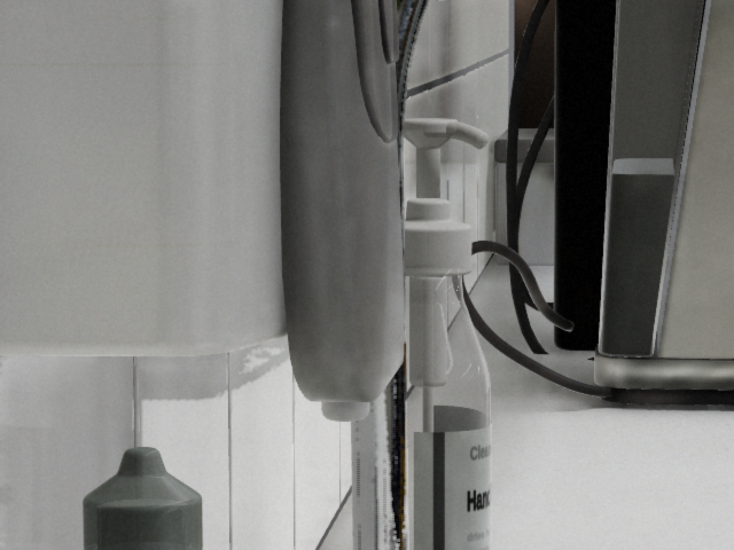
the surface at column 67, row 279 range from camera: 52 cm
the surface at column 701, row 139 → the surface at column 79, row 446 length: 112 cm
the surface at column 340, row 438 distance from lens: 154 cm
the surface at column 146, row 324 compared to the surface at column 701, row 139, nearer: The surface at column 146, row 324
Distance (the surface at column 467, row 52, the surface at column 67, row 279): 206 cm
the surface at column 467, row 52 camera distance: 256 cm
